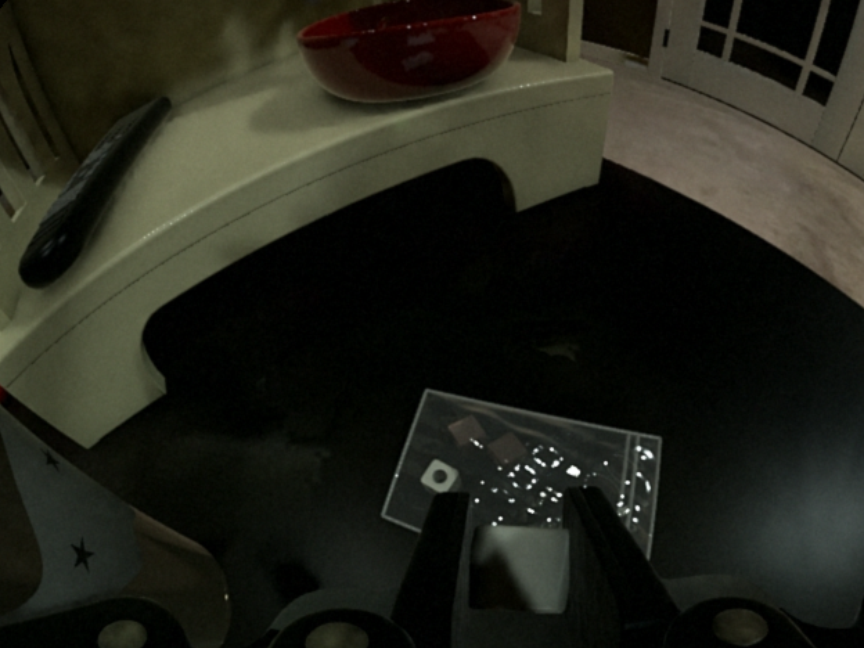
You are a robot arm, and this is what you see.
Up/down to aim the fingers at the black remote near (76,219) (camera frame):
up
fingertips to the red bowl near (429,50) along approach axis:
91 millimeters
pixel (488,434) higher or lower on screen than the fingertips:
higher
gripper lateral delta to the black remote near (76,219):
216 millimeters to the left
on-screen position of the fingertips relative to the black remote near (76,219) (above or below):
below
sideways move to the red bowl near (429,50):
33 millimeters to the left
